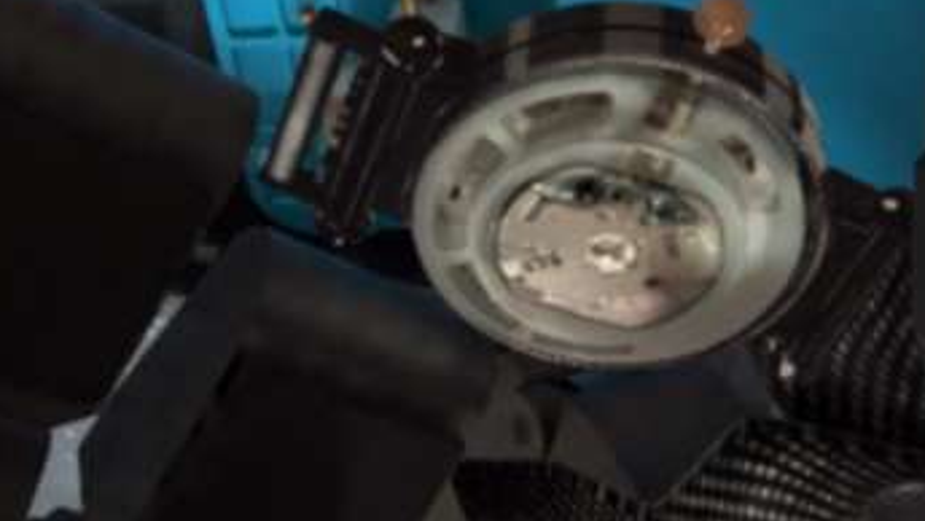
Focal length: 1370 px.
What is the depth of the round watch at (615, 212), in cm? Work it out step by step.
Real span ≈ 3.1 cm
Edge pixels: (414, 212), (803, 212)
Span in the image = 803 - 414 = 389 px
Distance from the camera = focal length * real span / span in the image = 1370 * 3.1 / 389 = 10.9 cm
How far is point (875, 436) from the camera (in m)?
0.137
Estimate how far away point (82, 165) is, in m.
0.095
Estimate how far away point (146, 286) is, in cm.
10.0
